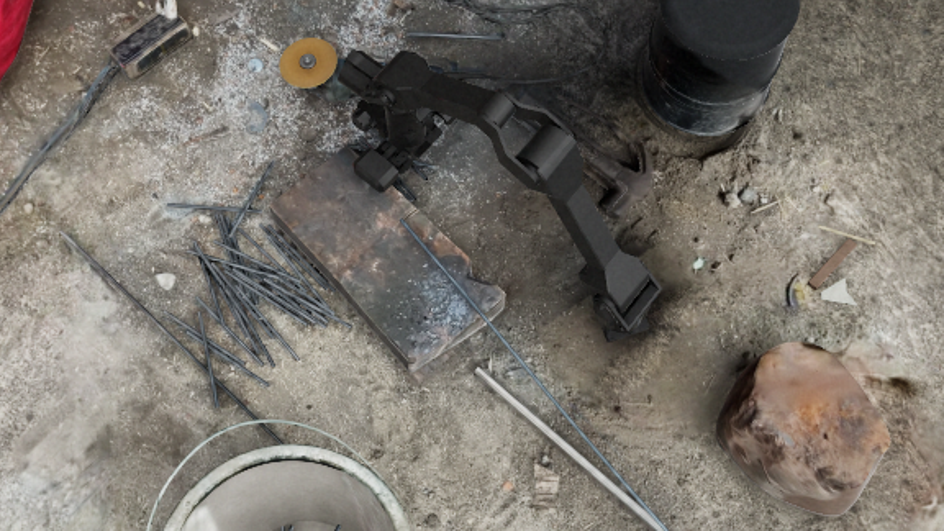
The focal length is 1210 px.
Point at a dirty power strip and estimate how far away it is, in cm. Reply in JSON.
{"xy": [164, 40], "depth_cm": 195.3}
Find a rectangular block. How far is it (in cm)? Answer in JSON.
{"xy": [322, 212], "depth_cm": 181.6}
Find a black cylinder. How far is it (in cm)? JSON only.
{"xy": [751, 5], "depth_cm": 169.9}
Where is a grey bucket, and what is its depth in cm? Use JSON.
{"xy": [241, 481], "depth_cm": 151.8}
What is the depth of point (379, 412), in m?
1.759
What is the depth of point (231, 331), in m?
1.804
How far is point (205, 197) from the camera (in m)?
1.919
